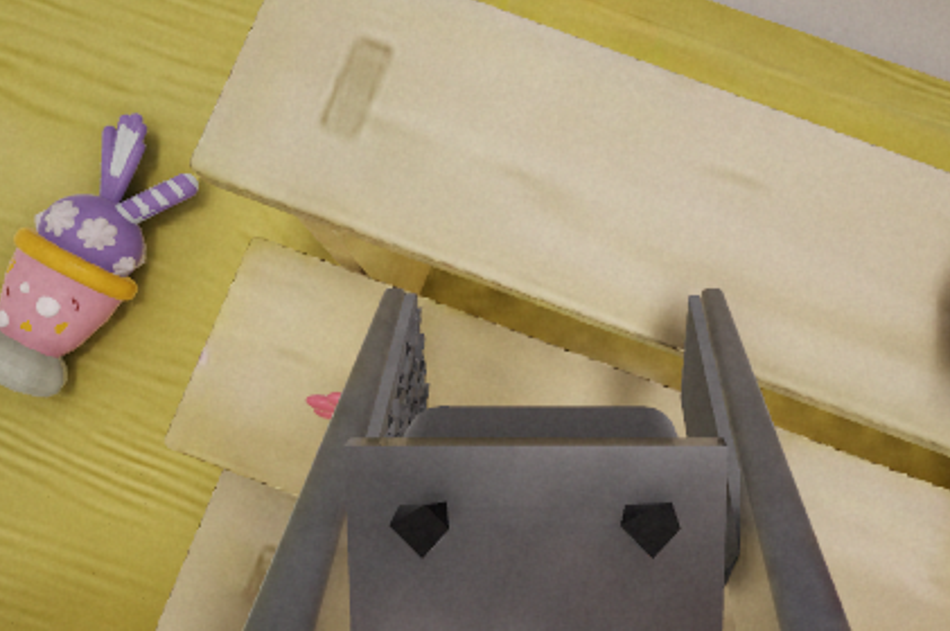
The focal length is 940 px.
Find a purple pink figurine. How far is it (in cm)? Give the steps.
Pixel: (98, 255)
Edges: (36, 225), (132, 299)
Size in the image = sqrt((132 - 36)^2 + (299 - 225)^2) = 121 px
Physical size ≈ 4.3 cm
Depth = focal length * physical size / size in the image = 940 * 4.3 / 121 = 33.4 cm
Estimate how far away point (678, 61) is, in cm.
39.5
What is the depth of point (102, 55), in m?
0.384
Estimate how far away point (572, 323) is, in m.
0.374
